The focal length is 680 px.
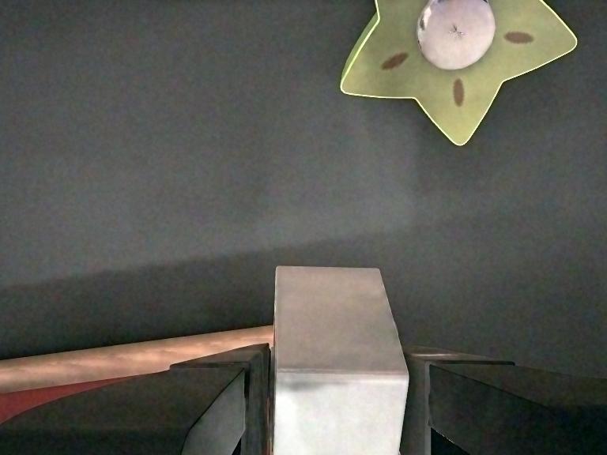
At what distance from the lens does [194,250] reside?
21.3 centimetres

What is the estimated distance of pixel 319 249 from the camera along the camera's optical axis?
0.213 metres

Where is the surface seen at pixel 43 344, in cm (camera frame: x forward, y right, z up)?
(23.0, -8.8, -3.9)

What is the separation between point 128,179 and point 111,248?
0.081ft

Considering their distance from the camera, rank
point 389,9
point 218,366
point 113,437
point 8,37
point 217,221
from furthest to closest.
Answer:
1. point 217,221
2. point 8,37
3. point 389,9
4. point 218,366
5. point 113,437

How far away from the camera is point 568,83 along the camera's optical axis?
0.189 m

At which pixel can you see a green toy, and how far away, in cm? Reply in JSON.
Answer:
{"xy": [400, 38], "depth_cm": 15.3}

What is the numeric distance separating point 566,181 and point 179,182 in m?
0.115

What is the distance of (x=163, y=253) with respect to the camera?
0.214m

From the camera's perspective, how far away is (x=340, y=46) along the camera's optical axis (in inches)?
7.28

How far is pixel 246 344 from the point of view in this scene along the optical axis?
0.712 feet

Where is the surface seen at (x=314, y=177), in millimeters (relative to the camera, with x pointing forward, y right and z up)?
(202, 3, 15)

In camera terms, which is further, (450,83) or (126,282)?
(126,282)

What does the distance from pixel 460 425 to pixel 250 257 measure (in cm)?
13.0

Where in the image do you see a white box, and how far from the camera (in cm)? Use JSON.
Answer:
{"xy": [351, 380], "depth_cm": 10.6}

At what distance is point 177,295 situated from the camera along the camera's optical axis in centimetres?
22.1

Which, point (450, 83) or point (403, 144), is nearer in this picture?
point (450, 83)

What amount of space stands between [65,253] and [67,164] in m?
0.030

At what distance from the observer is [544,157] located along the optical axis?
0.199m
